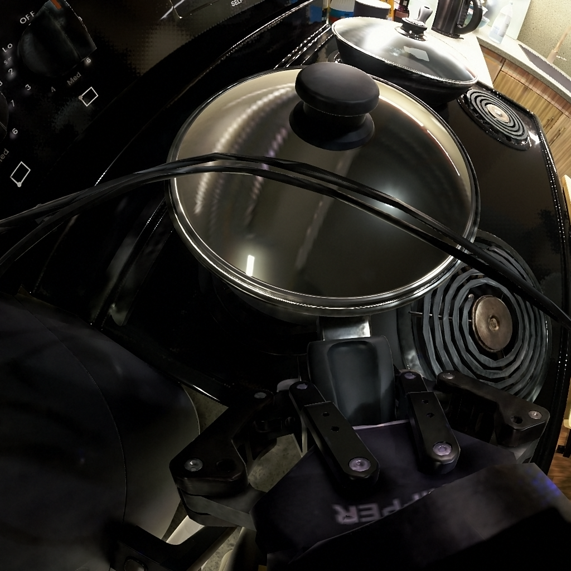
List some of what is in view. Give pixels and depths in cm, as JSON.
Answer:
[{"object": "cookware", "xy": [376, 35], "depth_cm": 29.9}]

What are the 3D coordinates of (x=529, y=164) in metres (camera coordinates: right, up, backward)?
(0.438, 0.217, -0.341)

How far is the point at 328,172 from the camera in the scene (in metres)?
0.11

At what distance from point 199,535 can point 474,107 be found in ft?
2.33

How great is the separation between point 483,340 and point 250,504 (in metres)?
0.27

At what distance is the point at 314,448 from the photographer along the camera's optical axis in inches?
3.25

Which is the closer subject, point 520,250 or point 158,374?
point 158,374

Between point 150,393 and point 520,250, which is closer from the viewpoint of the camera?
point 150,393

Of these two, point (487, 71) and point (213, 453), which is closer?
point (213, 453)

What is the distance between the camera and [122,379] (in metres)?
0.17

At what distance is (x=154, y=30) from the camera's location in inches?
5.87

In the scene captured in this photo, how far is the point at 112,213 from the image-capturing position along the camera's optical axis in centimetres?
23.4

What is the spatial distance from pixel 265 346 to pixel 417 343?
0.16 m

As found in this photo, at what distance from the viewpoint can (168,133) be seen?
10.12 inches

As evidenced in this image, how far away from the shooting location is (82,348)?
0.541 feet

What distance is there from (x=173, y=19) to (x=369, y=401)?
0.32m

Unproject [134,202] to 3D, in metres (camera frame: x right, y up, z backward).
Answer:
(-0.158, 0.086, -0.257)

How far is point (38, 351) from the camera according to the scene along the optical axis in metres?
0.11
